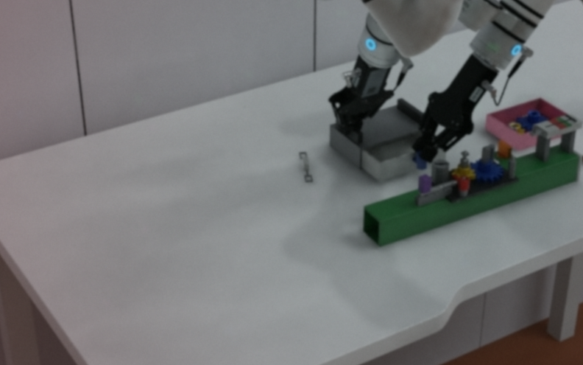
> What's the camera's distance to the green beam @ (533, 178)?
1.48 m.
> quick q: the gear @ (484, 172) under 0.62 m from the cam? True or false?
False.
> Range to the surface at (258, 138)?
1.63 m.
